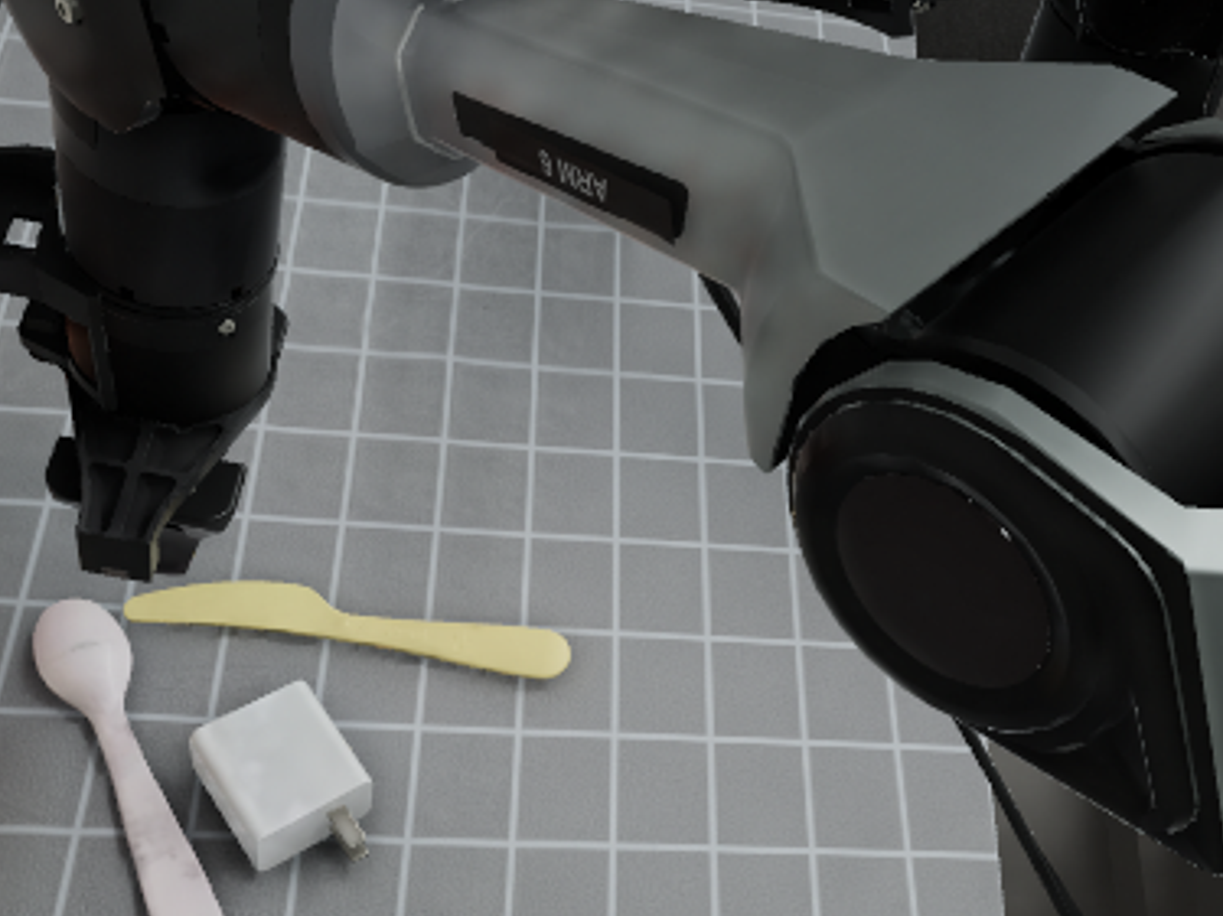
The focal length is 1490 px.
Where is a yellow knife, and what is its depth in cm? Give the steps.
Pixel: (497, 640)
Edge pixels: (145, 593), (570, 654)
Span in the image = √((570 - 145)² + (654 - 593)²) = 429 px
Physical span ≈ 16.9 cm
Depth = focal length × physical span / span in the image = 1490 × 16.9 / 429 = 58.7 cm
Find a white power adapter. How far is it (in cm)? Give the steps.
Pixel: (259, 790)
Edge pixels: (228, 825), (352, 749)
Span in the image = √((352 - 228)² + (825 - 749)²) = 145 px
Physical span ≈ 5.1 cm
Depth = focal length × physical span / span in the image = 1490 × 5.1 / 145 = 52.4 cm
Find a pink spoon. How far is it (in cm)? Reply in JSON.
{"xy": [66, 663], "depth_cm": 55.8}
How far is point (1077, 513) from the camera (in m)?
0.189
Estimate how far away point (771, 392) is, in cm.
22.6
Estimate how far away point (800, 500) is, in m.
0.221
